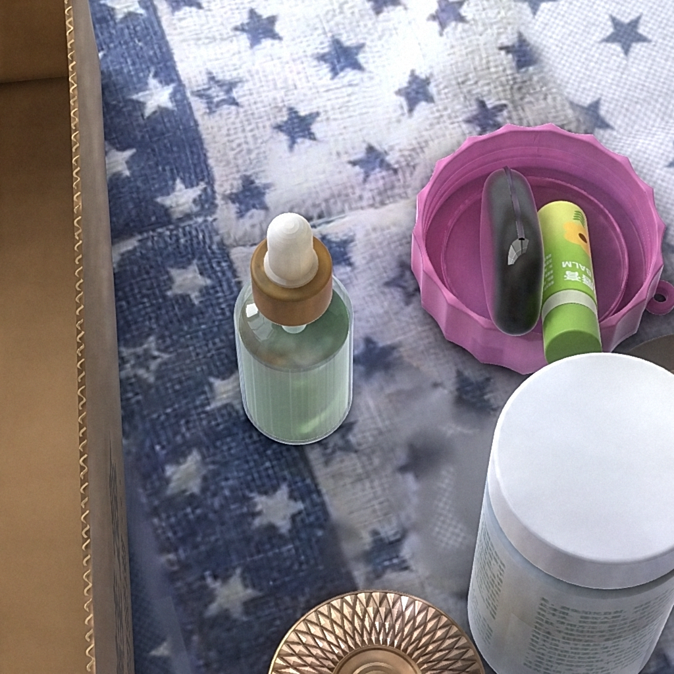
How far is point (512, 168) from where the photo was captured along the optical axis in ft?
1.78

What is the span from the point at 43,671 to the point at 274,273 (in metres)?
0.12

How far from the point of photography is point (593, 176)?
0.54m

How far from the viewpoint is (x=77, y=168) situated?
1.383 feet

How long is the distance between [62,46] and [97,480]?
7.26 inches

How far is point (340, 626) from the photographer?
443mm

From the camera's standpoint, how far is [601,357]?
0.41 meters

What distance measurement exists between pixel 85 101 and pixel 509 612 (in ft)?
0.52

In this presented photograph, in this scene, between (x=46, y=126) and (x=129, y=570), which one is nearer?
(x=129, y=570)

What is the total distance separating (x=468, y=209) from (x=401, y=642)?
0.15 m

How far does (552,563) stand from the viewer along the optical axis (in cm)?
39.3

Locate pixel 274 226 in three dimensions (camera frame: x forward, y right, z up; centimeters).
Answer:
(43.3, -1.4, 2.6)

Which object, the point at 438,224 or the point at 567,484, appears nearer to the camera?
the point at 567,484

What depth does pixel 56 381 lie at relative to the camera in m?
0.51

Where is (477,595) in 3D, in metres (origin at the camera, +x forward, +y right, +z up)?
(0.455, 0.034, -0.063)

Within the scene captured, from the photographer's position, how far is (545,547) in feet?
1.28
